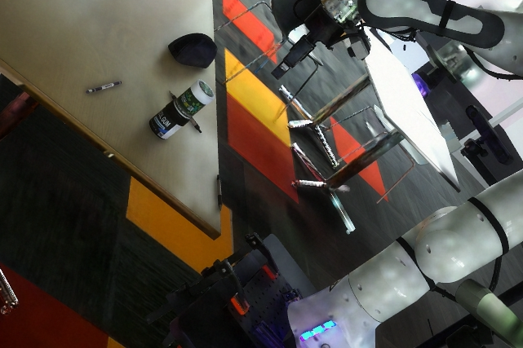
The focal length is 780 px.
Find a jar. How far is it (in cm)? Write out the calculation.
Position in the image: (161, 127)
Endpoints: (155, 115), (172, 134)
Apparent span = sqrt((172 - 155)^2 + (134 - 115)^2) = 25 px
Physical span ≈ 6.2 cm
Distance from the camera = focal length * physical span / apparent span = 780 * 6.2 / 25 = 193.4 cm
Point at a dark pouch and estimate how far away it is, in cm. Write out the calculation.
Position in the image: (187, 51)
Endpoints: (189, 65), (195, 33)
Apparent span = sqrt((195 - 189)^2 + (65 - 33)^2) = 33 px
Physical span ≈ 9.7 cm
Distance from the camera = focal length * physical span / apparent span = 780 * 9.7 / 33 = 229.3 cm
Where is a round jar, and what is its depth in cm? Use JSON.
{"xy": [188, 106], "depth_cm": 181.4}
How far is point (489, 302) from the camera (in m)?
0.83
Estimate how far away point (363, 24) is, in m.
1.62
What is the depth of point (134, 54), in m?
2.06
